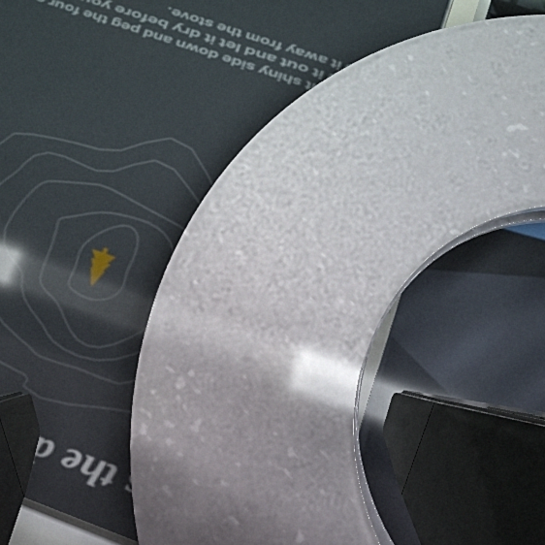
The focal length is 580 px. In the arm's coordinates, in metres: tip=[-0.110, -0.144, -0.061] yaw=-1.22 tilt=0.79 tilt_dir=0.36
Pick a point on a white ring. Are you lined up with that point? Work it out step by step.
White ring: pixel (311, 271)
Going straight down, the gripper lands at: (210, 384)
Gap right in the picture ~ 0.023 m
Gap up in the picture ~ 0.025 m
Picture right, in the arm's axes = (cos(yaw), sin(yaw)) = (cos(-1.22), sin(-1.22)) = (0.344, -0.939)
Picture up, in the arm's axes = (-sin(yaw), cos(yaw)) = (0.939, 0.344)
Move = gap right * picture right + gap up * picture up = 0.023 * (0.344, -0.939) + 0.025 * (0.939, 0.344) = (0.031, -0.013) m
Target = tip + move = (-0.110, -0.144) + (0.031, -0.013) = (-0.079, -0.157) m
Length of the move = sqrt(0.031**2 + (-0.013)**2) = 0.034 m
Lined up (within 0.02 m)? 0.034 >= 0.02, so no
